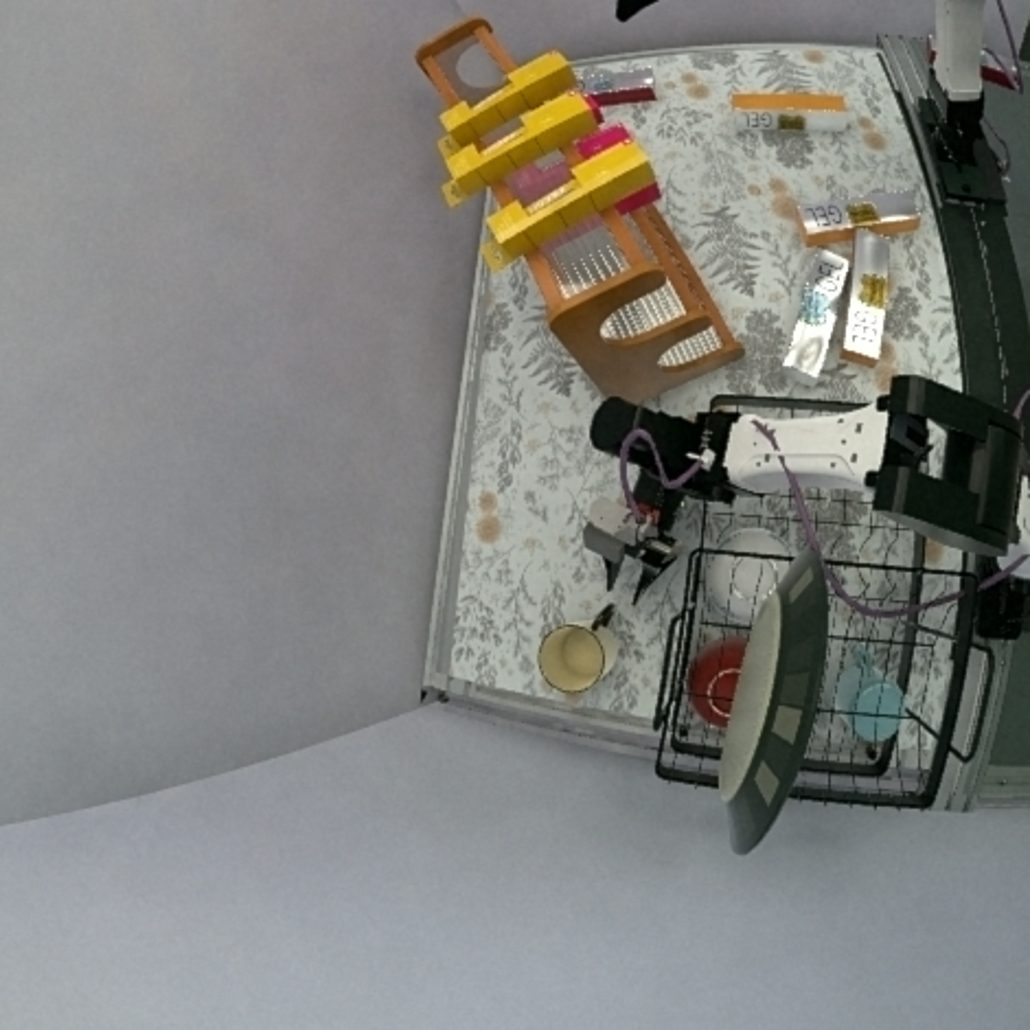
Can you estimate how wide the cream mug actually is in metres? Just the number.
0.101

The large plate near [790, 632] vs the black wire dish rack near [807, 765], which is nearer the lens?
large plate

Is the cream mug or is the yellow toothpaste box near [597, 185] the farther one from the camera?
cream mug

